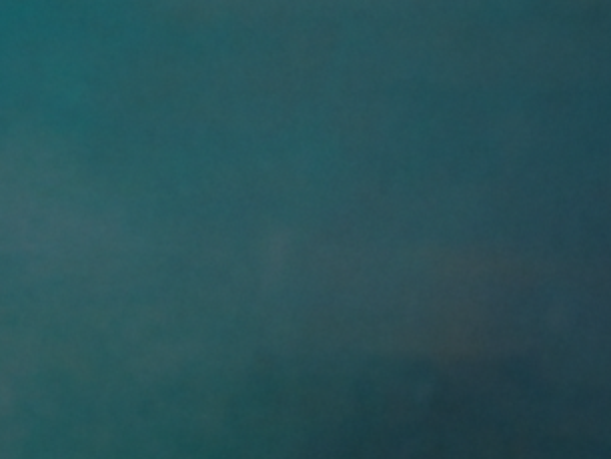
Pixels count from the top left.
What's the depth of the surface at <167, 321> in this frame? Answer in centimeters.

Somewhere near 11.2 cm.

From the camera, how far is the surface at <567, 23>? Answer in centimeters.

About 11.0 cm.

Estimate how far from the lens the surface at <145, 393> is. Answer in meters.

Roughly 0.112 m.

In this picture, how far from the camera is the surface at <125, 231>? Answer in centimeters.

It's about 11.3 cm away.

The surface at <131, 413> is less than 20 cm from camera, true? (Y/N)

Y

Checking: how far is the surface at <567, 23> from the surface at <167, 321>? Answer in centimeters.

Best guess: 4.7 cm.

